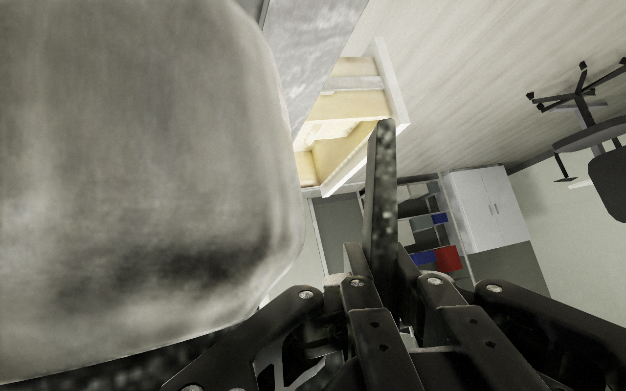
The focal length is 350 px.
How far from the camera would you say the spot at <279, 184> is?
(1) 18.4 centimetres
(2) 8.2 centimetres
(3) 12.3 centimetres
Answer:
(3) 12.3 centimetres
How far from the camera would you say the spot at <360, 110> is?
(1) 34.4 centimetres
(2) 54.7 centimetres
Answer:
(2) 54.7 centimetres
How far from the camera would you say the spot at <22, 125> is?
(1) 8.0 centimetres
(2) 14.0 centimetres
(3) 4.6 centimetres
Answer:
(1) 8.0 centimetres
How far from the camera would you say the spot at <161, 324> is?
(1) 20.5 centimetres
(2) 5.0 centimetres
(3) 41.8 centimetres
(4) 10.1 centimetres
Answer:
(4) 10.1 centimetres
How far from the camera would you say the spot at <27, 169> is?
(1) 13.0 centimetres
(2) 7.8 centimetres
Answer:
(2) 7.8 centimetres
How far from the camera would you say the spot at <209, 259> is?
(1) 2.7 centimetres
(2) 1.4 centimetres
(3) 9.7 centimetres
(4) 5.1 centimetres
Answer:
(3) 9.7 centimetres
